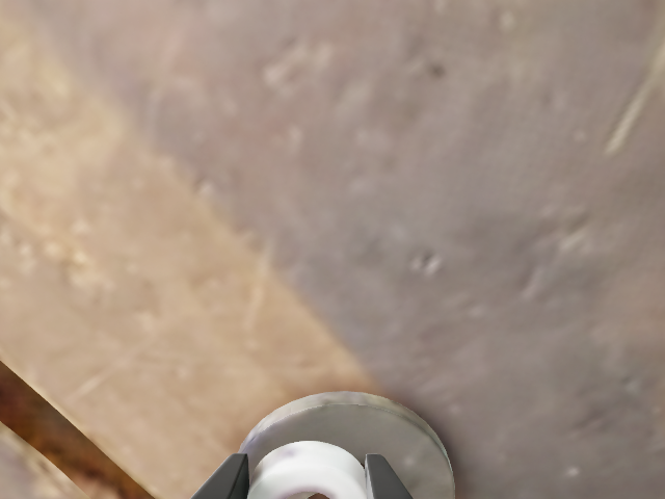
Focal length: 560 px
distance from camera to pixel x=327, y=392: 12.9 centimetres
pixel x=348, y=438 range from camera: 12.8 centimetres
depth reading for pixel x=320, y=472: 9.6 centimetres
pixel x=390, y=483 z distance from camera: 8.9 centimetres
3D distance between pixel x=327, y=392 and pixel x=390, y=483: 4.2 centimetres
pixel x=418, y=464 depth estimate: 13.0 centimetres
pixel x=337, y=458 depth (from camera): 9.9 centimetres
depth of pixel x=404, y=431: 12.7 centimetres
